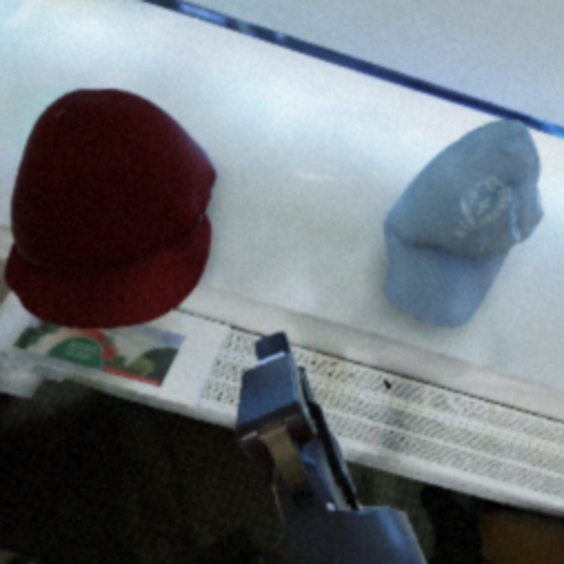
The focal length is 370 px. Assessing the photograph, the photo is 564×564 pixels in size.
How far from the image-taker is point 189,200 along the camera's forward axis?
17.15 inches

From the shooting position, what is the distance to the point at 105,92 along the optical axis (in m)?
0.41

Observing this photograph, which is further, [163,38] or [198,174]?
[163,38]

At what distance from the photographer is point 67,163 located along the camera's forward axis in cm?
38.1

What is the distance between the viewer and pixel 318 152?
0.50m

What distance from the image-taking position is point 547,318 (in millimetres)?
365

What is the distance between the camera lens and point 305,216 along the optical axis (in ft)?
1.50

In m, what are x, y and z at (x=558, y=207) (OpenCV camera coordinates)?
(0.391, -0.102, 0.433)

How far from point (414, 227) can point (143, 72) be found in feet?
1.43

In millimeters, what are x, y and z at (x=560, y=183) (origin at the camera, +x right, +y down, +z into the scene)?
(410, -142, 451)

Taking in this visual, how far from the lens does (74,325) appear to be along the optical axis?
16.18 inches

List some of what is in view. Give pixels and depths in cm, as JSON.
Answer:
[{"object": "light blue cap", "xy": [427, 274], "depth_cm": 35.9}, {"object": "dark red cap", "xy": [138, 176], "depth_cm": 39.8}]

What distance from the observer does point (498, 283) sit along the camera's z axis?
0.39 metres

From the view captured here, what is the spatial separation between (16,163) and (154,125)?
196 millimetres

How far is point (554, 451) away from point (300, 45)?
26.76 inches

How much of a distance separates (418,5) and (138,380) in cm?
58.9
